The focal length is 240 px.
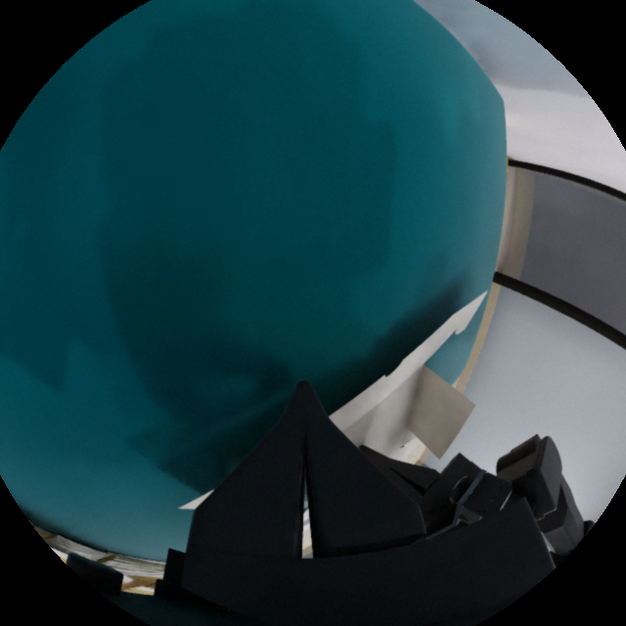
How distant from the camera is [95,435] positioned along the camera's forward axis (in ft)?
0.203

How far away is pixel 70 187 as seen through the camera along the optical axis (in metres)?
0.035

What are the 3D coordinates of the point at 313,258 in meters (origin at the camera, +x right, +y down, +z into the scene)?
(0.000, -0.021, 0.093)

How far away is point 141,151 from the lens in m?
0.044

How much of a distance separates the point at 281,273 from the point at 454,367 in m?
0.320

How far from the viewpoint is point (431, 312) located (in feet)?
0.582

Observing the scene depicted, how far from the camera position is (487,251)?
0.222 m

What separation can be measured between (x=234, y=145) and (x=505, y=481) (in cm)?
18.9

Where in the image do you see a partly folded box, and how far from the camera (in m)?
[409,415], 0.253 m

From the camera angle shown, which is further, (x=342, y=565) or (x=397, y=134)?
(x=397, y=134)

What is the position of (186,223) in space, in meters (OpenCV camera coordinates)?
(-0.037, -0.026, 0.061)

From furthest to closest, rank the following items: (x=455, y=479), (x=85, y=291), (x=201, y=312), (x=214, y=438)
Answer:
(x=455, y=479)
(x=214, y=438)
(x=201, y=312)
(x=85, y=291)

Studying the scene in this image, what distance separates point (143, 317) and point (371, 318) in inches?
4.28

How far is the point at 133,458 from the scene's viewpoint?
7.6cm

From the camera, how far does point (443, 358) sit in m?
0.249

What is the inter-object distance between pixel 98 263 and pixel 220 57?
7.3 cm

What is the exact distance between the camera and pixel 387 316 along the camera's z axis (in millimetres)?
140

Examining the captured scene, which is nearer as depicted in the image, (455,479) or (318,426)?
(318,426)
